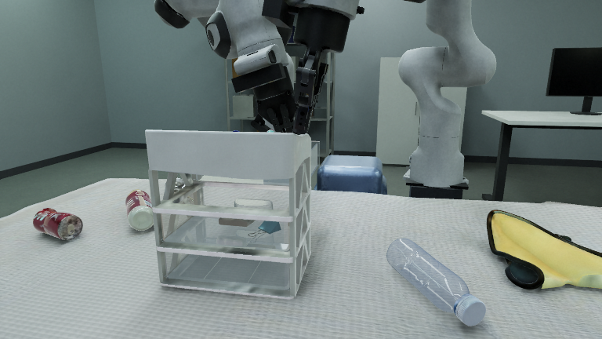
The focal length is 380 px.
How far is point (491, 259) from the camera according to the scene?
0.672m

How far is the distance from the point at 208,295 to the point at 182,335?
0.290 feet

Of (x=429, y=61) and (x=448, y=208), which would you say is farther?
(x=429, y=61)

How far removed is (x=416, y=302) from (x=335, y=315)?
12.3 cm

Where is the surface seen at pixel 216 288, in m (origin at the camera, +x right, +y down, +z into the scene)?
(-0.127, 0.179, 0.573)

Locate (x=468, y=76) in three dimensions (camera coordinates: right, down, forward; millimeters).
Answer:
(443, -246, 1008)

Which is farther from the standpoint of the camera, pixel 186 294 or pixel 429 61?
pixel 429 61

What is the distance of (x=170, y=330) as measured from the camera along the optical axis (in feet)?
1.614

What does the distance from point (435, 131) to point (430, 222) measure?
335mm

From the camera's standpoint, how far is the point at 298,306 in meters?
0.536

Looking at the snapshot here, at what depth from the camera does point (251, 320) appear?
0.507 m

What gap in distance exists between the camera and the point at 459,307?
479 millimetres

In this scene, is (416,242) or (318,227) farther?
(318,227)

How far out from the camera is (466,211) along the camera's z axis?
2.954 ft

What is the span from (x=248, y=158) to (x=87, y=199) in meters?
0.697

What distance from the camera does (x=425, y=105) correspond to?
3.529ft

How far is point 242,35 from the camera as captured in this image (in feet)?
2.244
